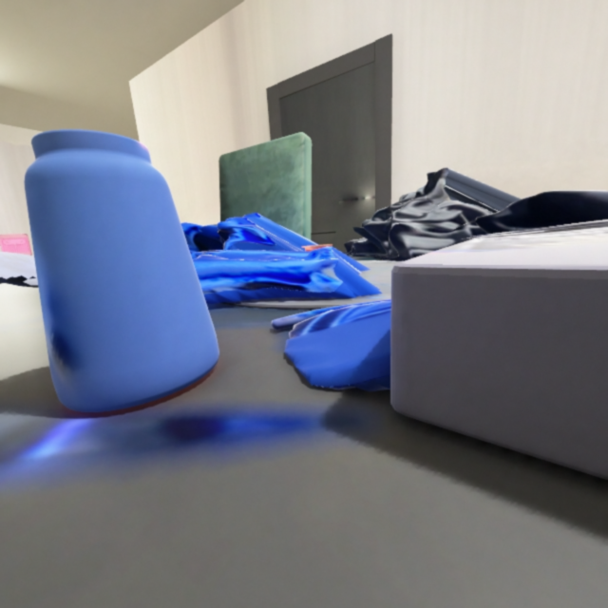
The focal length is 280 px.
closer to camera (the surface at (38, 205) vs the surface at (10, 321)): the surface at (38, 205)
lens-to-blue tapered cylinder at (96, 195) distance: 8.0 centimeters
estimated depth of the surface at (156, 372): 8.9 centimeters
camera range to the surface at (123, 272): 8.4 centimeters
